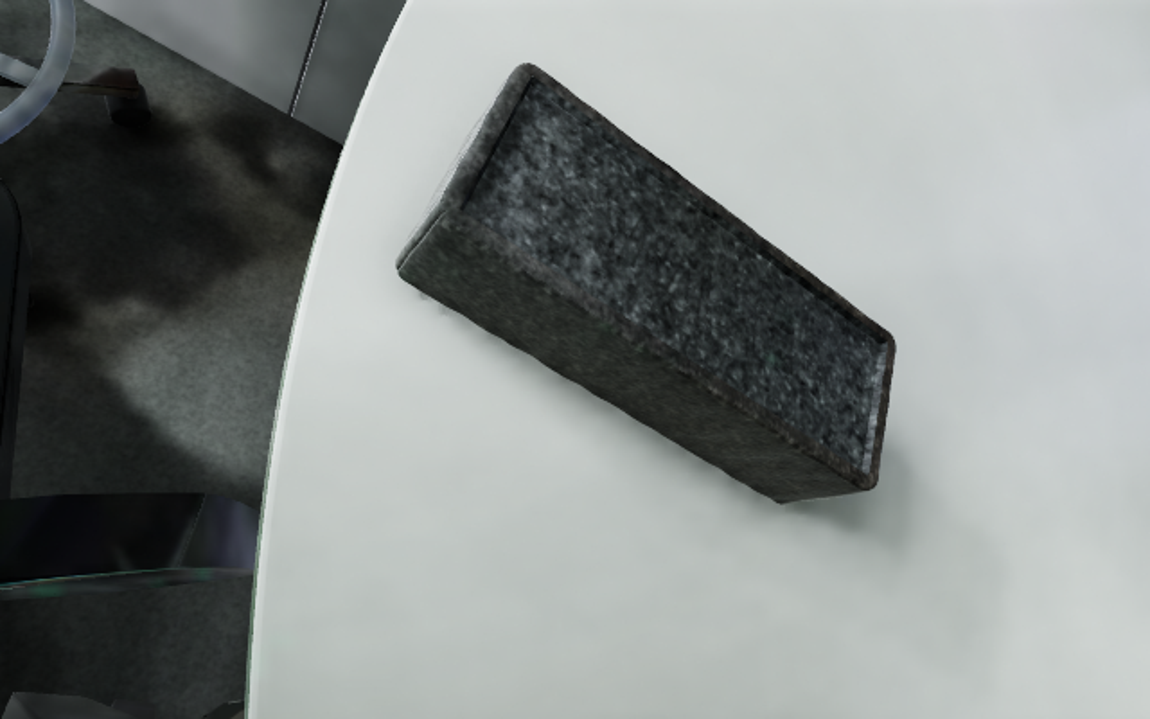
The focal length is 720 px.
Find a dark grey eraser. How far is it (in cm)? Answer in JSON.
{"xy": [789, 378], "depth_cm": 17.6}
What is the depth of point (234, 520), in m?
0.195
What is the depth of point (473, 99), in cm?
18.9
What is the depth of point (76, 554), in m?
0.142
